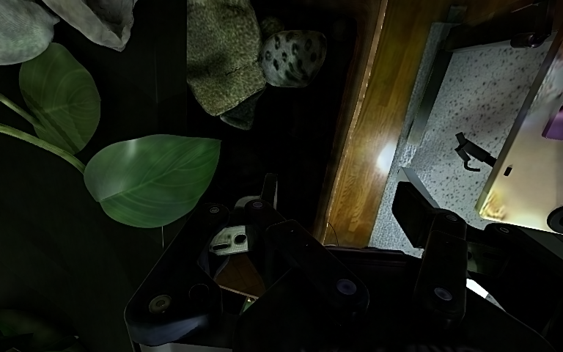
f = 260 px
### Which would the camera see as farther away: point column 202, row 119 or point column 108, row 154? Return JSON.
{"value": "point column 202, row 119"}

### Which one is closer to the lens, point column 157, row 221 or the green trailing plant seen at column 131, row 183, in this image? Return JSON.
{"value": "green trailing plant seen at column 131, row 183"}

### Is point column 479, row 9 farther from the camera than point column 48, row 92, or is it the other way around? Return JSON.
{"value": "point column 479, row 9"}

### Tell me the distance from the viewpoint to point column 418, row 48. Give it in mm. Return JSON.
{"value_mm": 1356}

### At what distance from the camera does point column 468, row 87 appear in mm? Return JSON.
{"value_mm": 1363}

### How far is point column 108, row 154 from the green trailing plant seen at column 131, row 183 in mm? Return JSON.
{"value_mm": 26}

### What's the straight distance from point column 202, row 119 over to point column 468, row 87 in mm? Return JSON.
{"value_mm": 1525}

### need distance point column 157, row 221 to point column 479, row 9
Give it in mm. Return JSON.
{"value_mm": 1690}

